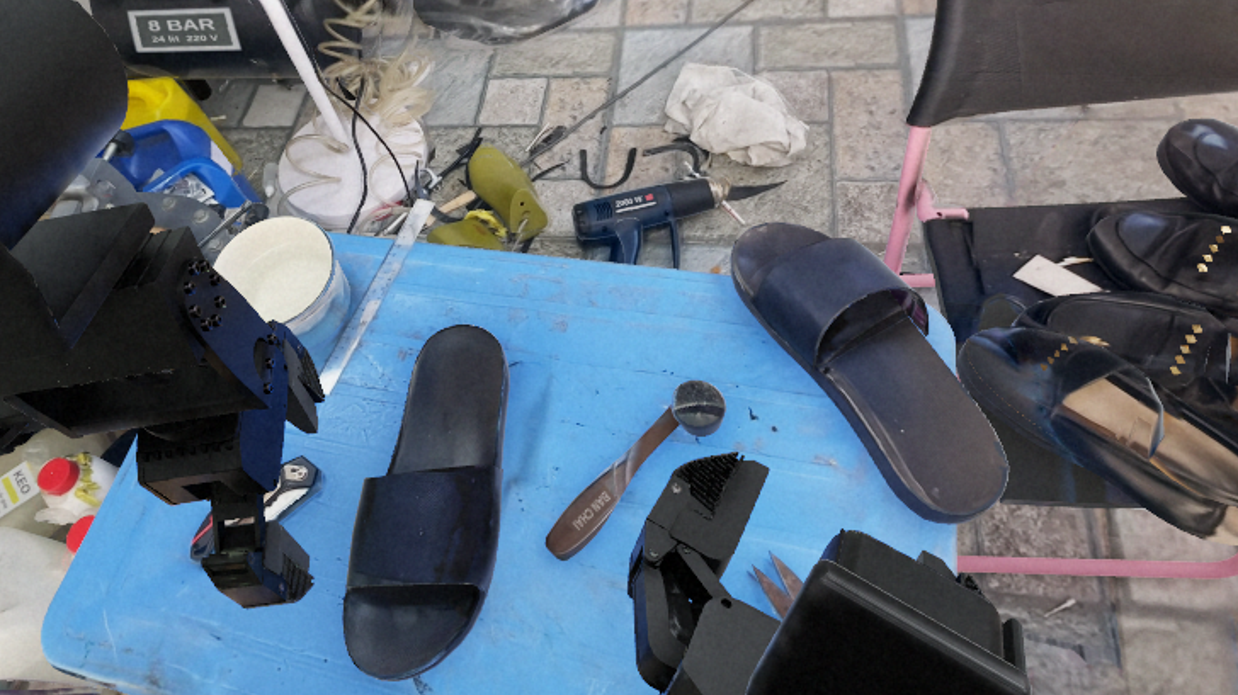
Input: How much jaw opening does the black slide sandal near 846,322 require?
Output: 99 mm
Input: How much distance separates the camera from the brown shoe brush?
Output: 622 mm
Input: Which has the larger depth value, the white rag or the black slide sandal near 846,322?
Output: the white rag
Input: Estimate the camera's range to the black loafer near 1002,366.
Output: 753 mm
